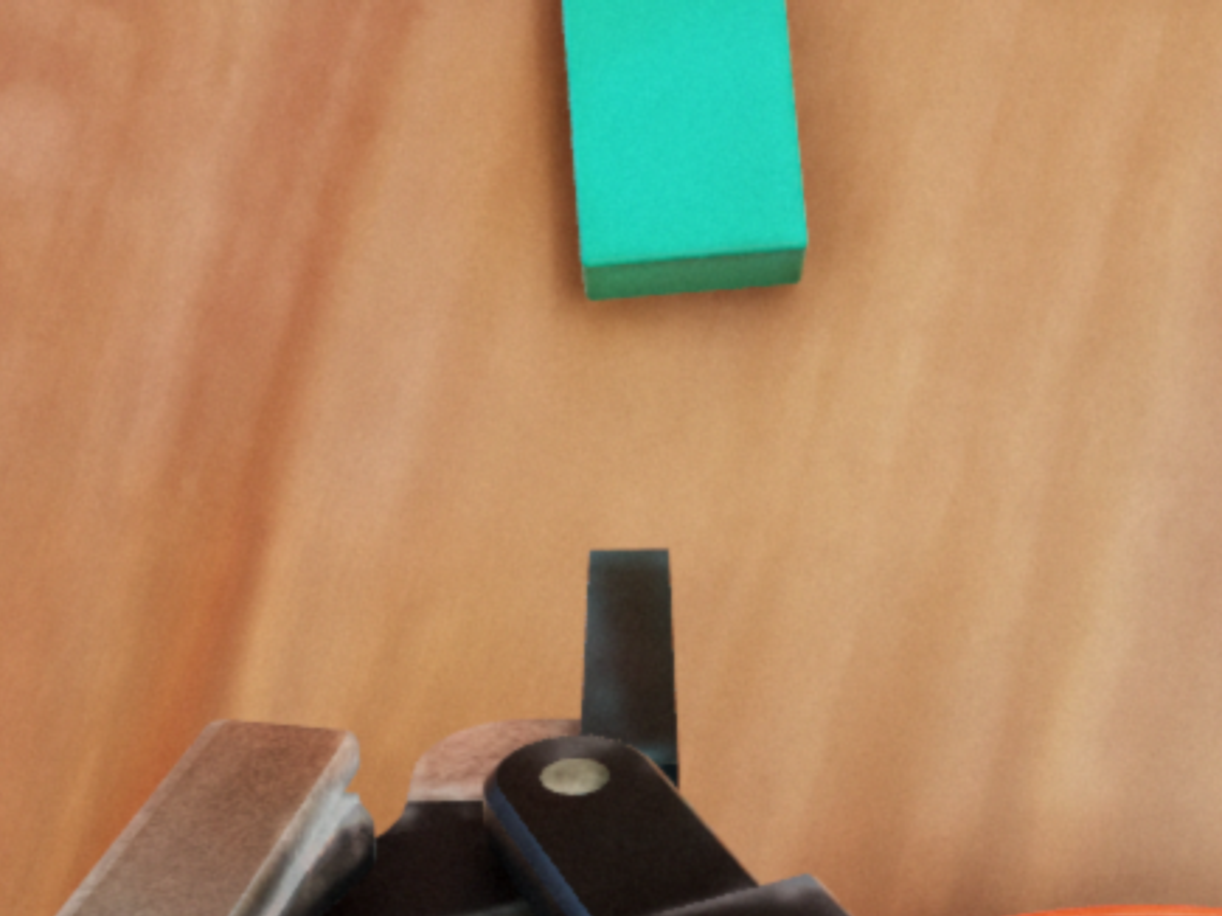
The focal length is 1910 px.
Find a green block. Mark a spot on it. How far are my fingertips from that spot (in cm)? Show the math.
Where the fingertips would meet: at (985, 621), depth ≈ 17.0 cm
Green block: at (706, 189), depth ≈ 24.7 cm
Forward = object depth - fingertip depth = 24.7 - 17.0 = 7.7 cm
Right of the fingertips ≈ -2.0 cm
Down from the fingertips ≈ -5.8 cm
Total distance = √(forward² + right² + down²) = √(7.7² + (-2.0)² + (-5.8)²) = 9.8 cm
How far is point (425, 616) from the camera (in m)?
0.254
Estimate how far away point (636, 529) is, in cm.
25.4
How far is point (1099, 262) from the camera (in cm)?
25.8
